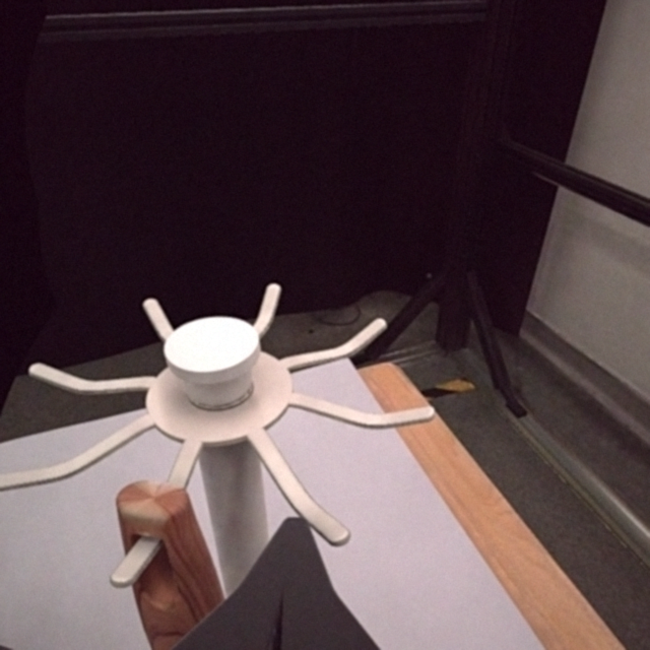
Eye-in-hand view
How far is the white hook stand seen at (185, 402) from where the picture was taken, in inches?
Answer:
The white hook stand seen at (185, 402) sits about 6.0in away.
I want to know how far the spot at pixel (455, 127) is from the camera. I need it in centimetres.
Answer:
That's 177.8cm.
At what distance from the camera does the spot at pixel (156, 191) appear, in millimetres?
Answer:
I'd say 1705mm.
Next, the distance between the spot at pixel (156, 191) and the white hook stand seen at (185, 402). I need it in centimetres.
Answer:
They're about 167.9cm apart.
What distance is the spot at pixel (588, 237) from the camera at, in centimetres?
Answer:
The depth is 164.6cm.
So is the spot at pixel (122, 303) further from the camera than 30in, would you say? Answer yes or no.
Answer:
yes
